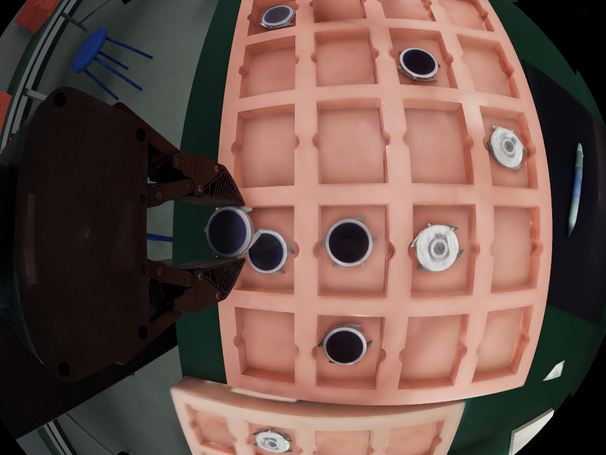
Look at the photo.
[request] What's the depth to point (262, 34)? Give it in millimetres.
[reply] roughly 223 mm
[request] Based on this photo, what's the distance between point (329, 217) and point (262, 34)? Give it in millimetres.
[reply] roughly 226 mm
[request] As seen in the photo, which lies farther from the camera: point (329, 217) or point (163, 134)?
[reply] point (163, 134)
